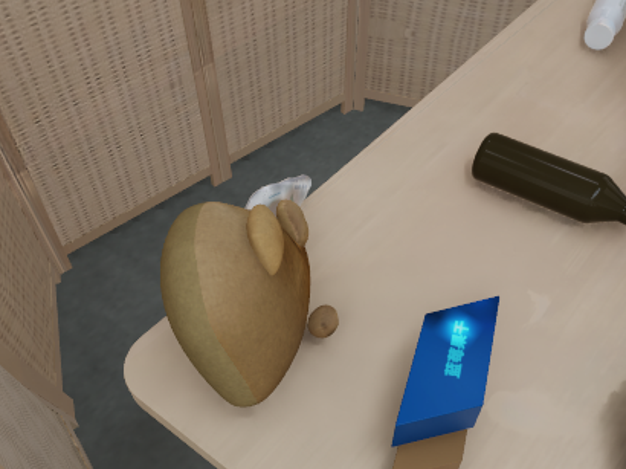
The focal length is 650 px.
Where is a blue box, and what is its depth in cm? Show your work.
Position in the image: (443, 355)
Edges: (433, 436), (469, 302)
Apparent size = sqrt((469 - 433)**2 + (436 - 302)**2) = 139 px
Physical size ~ 12.9 cm
Depth = focal length * physical size / apparent size = 650 * 12.9 / 139 = 60.3 cm
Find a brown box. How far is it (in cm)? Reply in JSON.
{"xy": [420, 468], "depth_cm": 55.8}
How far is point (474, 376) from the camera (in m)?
0.559
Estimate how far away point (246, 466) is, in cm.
60.8
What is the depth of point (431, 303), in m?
0.717
